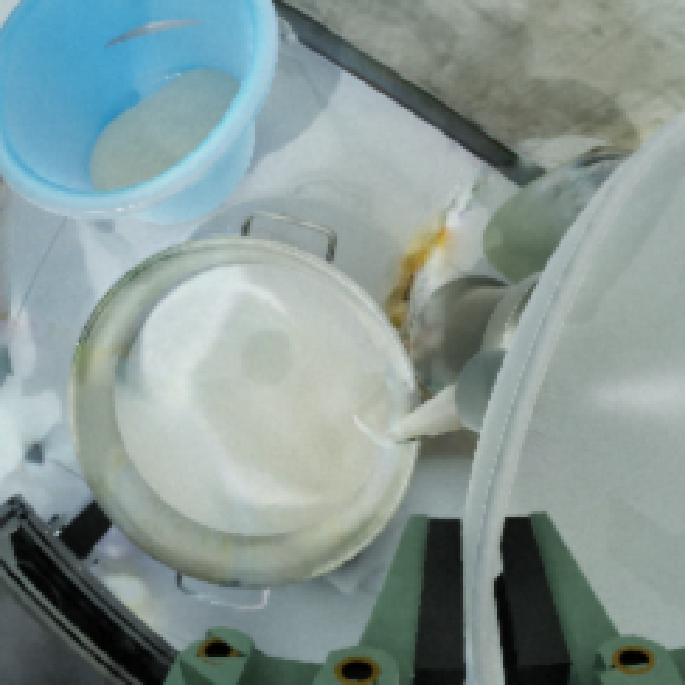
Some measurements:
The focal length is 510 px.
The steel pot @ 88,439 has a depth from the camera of 0.566 m.
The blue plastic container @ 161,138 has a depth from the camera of 0.641 m.
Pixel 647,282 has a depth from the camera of 0.183 m.
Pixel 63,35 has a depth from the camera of 0.488 m.
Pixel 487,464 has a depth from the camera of 0.090 m.
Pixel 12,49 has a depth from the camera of 0.421 m.
